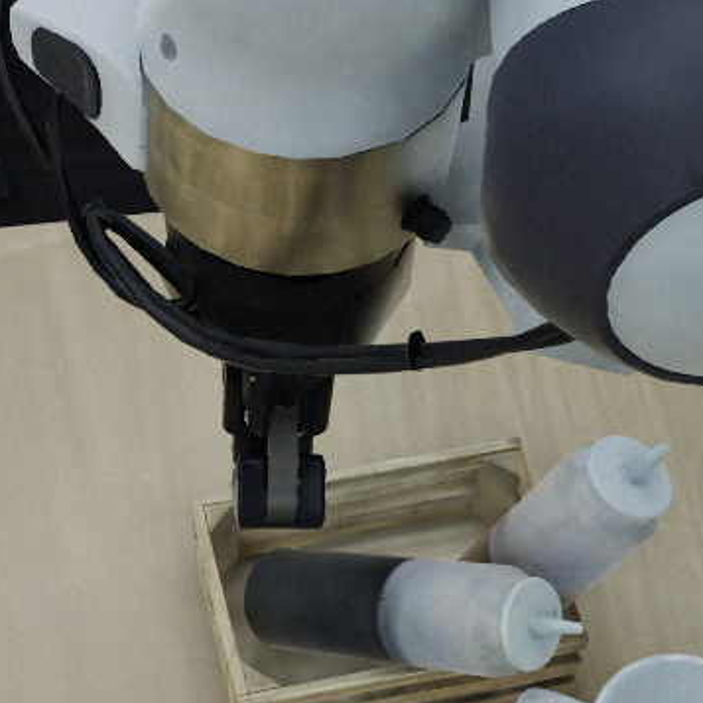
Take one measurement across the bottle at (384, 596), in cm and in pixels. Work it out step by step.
Physical size ~ 4.7 cm
Edge pixels: (378, 661), (389, 555)
Apparent size = sqrt((389 - 378)**2 + (661 - 555)**2) = 107 px
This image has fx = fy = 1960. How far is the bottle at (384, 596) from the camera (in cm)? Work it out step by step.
Depth = focal length * physical size / apparent size = 1960 * 4.7 / 107 = 86.1 cm
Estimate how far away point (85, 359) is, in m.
1.024
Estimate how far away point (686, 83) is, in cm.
37.6
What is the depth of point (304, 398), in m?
0.591
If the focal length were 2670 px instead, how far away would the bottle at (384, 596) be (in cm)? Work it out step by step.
Depth = focal length * physical size / apparent size = 2670 * 4.7 / 107 = 117.3 cm
